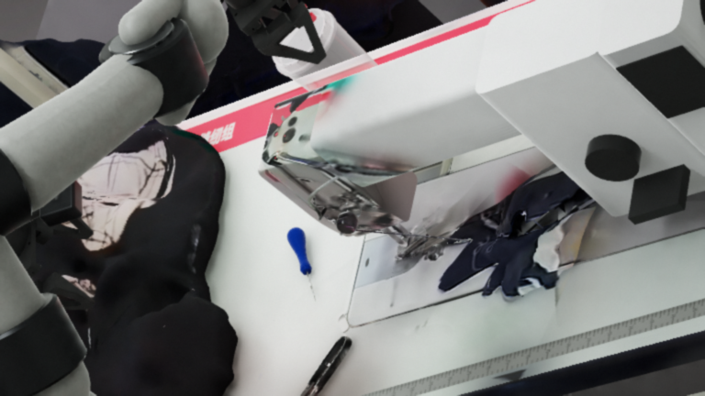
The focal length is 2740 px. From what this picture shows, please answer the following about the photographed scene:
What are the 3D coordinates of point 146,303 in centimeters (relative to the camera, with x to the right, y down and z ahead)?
(-23.5, 12.1, 313.2)

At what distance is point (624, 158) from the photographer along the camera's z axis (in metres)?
2.68

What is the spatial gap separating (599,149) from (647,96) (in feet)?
0.33

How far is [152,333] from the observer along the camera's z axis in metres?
3.07

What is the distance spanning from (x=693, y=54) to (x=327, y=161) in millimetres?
462

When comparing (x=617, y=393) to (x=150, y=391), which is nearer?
(x=150, y=391)

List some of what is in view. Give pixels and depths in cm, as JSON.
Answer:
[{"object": "thread snips", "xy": [329, 373], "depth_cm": 295.9}, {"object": "blue handled awl", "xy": [298, 236], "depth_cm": 311.6}]

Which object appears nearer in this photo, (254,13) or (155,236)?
(254,13)

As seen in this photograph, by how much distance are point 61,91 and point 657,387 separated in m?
0.91

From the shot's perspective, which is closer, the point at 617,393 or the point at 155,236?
the point at 155,236

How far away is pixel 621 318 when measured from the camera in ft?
8.88

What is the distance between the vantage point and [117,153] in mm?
3434

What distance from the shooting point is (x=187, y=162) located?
333.2 cm

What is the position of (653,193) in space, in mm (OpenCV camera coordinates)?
(297, -4, 2705)

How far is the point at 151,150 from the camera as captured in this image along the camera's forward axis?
3.41 m

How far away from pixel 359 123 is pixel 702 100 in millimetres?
377

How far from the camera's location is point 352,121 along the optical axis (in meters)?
2.79

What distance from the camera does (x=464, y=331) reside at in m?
2.85
